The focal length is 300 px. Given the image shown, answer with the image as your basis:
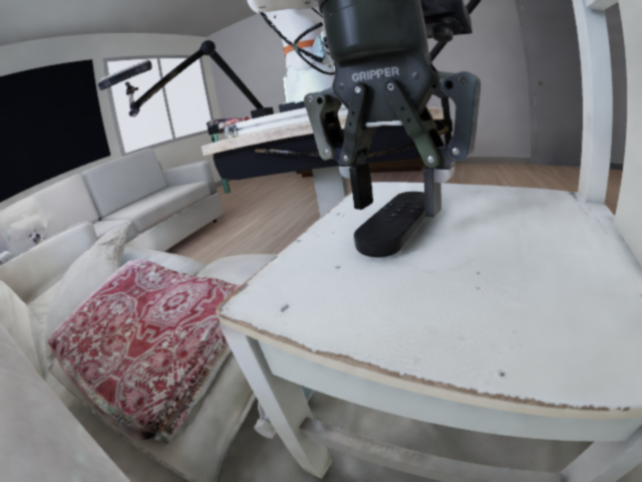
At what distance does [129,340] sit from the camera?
16.65 inches

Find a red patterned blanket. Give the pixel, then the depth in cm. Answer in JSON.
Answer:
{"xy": [148, 383], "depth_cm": 33.9}

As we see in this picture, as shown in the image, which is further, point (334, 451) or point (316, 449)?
point (334, 451)

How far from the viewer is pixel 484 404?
0.098 meters

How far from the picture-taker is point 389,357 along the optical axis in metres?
0.124

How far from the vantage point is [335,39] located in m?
0.169

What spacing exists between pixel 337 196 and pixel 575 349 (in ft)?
2.424

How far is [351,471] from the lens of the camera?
0.306 m

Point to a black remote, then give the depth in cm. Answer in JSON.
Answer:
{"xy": [381, 236], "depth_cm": 20.2}

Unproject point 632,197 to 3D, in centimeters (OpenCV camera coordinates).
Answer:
(23.4, -3.3, 13.3)

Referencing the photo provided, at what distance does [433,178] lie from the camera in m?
0.197

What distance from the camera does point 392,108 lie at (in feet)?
0.628

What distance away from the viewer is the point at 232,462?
13.65 inches

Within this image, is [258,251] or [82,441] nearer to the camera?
[82,441]

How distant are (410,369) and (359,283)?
0.072m

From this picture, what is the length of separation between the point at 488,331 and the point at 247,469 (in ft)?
1.289

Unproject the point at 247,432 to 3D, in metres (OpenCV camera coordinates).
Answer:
(-0.118, 0.306, 0.398)

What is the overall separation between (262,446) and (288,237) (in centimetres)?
169.4

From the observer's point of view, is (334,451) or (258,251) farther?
(258,251)
